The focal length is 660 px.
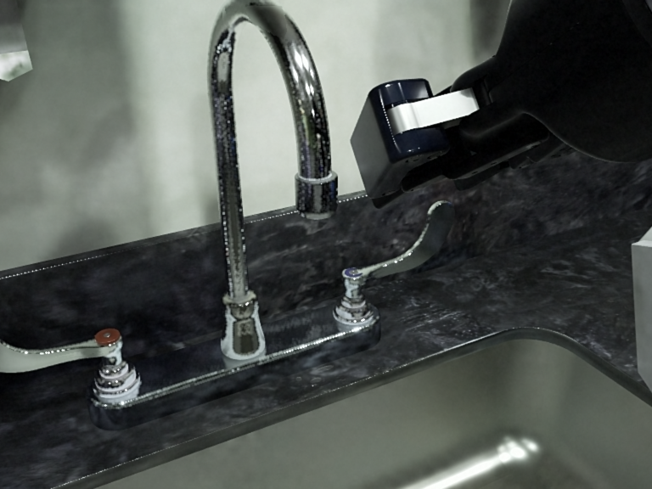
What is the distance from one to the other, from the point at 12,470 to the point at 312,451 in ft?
0.74

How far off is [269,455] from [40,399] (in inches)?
7.34

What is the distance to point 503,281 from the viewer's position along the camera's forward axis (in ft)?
2.19

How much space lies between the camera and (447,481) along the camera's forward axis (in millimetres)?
614

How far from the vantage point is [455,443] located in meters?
0.63

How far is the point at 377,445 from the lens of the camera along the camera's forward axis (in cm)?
57.6

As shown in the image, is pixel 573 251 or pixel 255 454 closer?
pixel 255 454

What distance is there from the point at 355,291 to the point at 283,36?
0.28m

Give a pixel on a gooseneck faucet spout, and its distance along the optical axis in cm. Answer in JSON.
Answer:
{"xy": [317, 172], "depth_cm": 33.4}

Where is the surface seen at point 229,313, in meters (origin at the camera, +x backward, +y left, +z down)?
(-0.504, 0.074, 0.053)

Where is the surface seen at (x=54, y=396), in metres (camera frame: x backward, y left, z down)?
(-0.516, 0.215, 0.121)

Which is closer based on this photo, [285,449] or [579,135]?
[579,135]

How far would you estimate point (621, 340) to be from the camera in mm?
576

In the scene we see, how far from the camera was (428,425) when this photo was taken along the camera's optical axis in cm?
59.8

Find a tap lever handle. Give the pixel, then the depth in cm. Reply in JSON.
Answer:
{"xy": [437, 233], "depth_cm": 58.1}

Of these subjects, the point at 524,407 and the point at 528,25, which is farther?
the point at 524,407

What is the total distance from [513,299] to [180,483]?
34.8 centimetres

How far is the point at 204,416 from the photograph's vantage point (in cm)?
49.5

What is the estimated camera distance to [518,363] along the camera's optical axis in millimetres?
619
